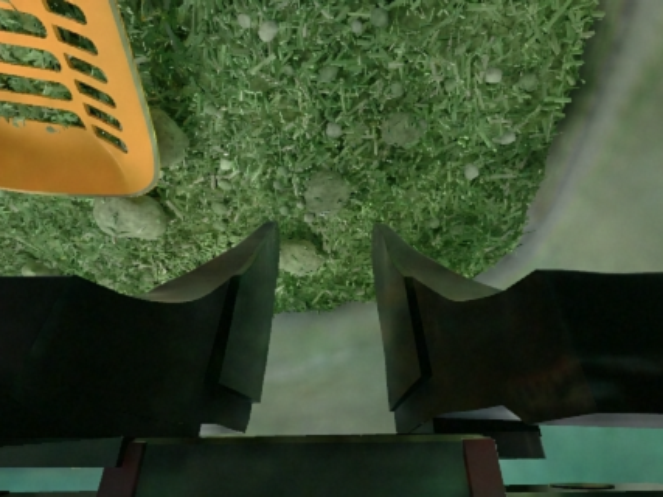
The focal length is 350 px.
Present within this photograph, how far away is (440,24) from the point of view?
4.67 inches

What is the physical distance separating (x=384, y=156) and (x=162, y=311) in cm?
12.2

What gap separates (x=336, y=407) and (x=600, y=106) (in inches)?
7.55

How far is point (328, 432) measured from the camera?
18.9 cm

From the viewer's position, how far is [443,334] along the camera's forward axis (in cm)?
6.5

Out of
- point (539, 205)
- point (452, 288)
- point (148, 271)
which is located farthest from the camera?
point (148, 271)

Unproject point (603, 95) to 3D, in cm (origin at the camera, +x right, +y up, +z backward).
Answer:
(11.1, 6.3, -13.9)

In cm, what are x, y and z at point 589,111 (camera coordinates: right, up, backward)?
(11.1, 5.9, -14.6)

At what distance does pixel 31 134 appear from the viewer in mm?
144

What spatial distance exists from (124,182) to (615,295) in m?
0.151

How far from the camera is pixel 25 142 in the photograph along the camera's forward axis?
14.4cm

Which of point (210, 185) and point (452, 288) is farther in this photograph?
point (210, 185)

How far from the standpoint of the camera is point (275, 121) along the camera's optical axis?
142 mm

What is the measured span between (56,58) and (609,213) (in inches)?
8.77

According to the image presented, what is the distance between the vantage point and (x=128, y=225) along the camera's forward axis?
0.162m

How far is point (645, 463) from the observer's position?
12.1cm

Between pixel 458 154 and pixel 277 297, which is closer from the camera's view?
pixel 458 154

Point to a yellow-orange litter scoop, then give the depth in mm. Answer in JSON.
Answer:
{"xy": [115, 176], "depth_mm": 138}
